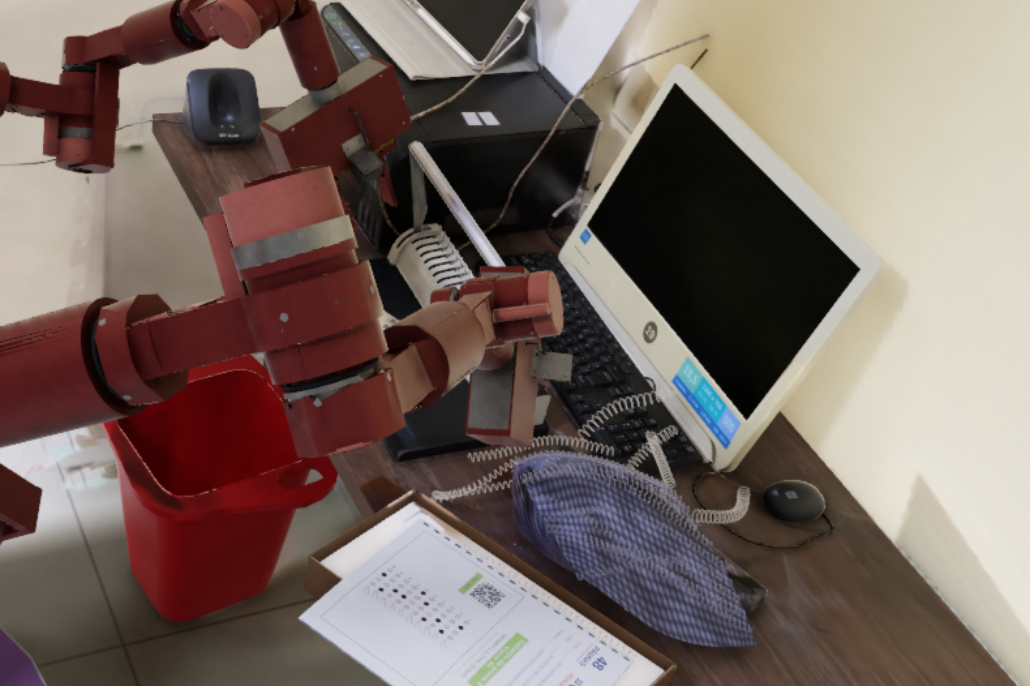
[request] Tell me if the dark wedge-shaped electronic gadget near x=226, y=102 is wider than 20 cm.
[reply] no
[request] Pick the farther one: the dark wedge-shaped electronic gadget near x=226, y=102 or the cardboard box near x=321, y=578.
[reply] the dark wedge-shaped electronic gadget
